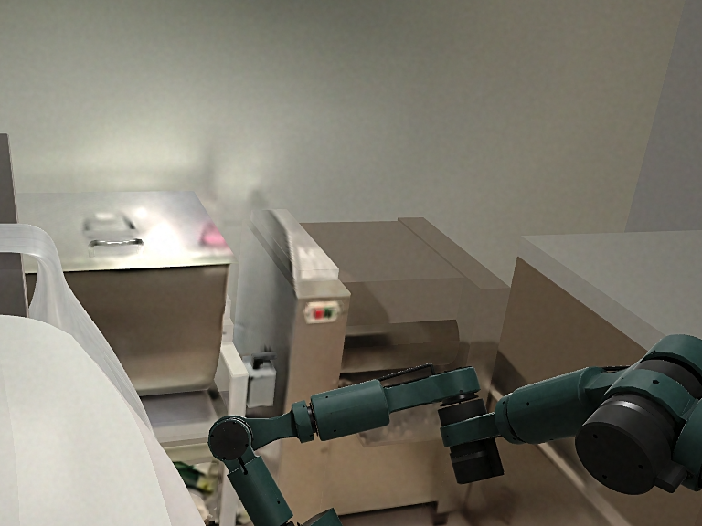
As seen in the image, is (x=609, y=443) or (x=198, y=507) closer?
(x=609, y=443)

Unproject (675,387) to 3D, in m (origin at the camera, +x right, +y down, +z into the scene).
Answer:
(0.281, 0.108, 0.750)

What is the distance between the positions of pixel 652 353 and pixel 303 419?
0.430m

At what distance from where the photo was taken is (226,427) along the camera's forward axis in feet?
3.352

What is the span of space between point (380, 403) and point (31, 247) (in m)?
0.581

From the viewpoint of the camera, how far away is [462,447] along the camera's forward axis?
1048 mm

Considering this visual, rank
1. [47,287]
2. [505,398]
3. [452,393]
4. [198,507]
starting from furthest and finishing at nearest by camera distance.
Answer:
1. [198,507]
2. [452,393]
3. [505,398]
4. [47,287]

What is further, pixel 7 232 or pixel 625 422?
pixel 625 422

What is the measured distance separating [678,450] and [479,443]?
0.352 metres

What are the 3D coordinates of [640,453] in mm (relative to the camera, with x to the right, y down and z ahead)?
(238, 157, 711)

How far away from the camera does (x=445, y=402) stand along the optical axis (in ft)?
3.522

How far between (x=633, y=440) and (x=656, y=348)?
0.431ft

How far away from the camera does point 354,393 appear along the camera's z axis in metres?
1.058

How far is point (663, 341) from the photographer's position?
0.817 meters

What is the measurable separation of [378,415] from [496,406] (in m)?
0.147

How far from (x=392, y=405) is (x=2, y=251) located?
0.617 meters

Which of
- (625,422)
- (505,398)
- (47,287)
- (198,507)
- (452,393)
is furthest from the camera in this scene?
(198,507)

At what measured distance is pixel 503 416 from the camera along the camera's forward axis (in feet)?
3.211

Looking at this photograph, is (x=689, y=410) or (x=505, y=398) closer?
(x=689, y=410)

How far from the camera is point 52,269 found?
1.825ft

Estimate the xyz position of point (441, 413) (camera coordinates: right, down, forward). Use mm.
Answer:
(112, 188, 1070)

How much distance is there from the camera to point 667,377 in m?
0.758

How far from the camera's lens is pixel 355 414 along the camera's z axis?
1.047m
